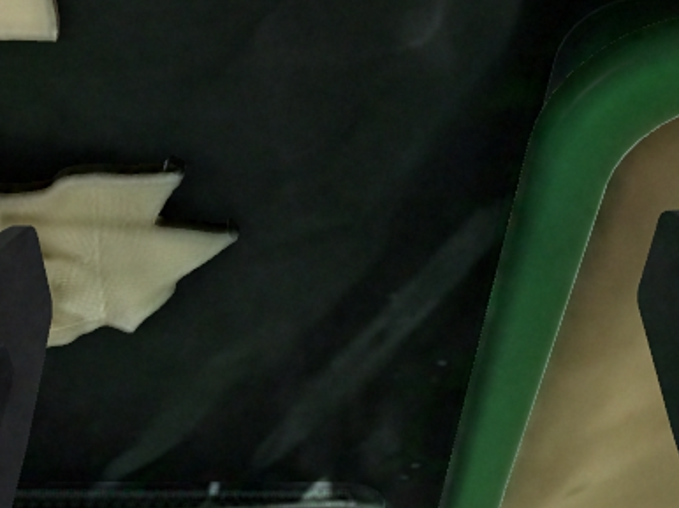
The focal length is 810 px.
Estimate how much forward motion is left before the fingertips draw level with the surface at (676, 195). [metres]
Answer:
about 0.034 meters
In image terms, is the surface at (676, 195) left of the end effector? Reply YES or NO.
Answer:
NO
